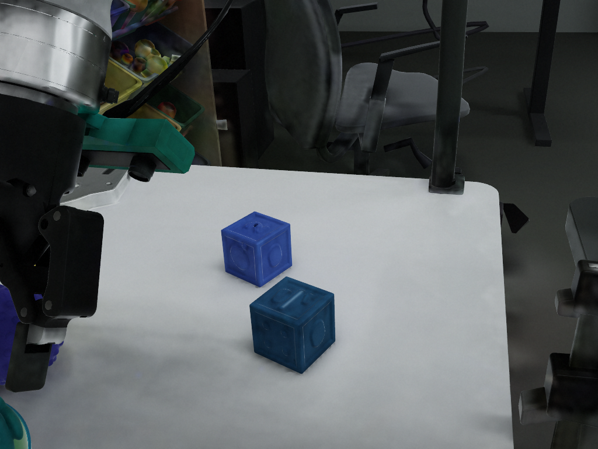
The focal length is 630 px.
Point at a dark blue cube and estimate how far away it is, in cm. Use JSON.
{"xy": [290, 308], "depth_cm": 54.4}
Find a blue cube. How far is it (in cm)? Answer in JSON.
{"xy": [251, 239], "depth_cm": 64.9}
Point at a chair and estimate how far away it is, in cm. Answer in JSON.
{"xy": [312, 93], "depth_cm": 198.6}
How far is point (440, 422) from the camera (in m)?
0.492
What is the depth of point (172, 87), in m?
2.192
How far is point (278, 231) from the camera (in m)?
0.663
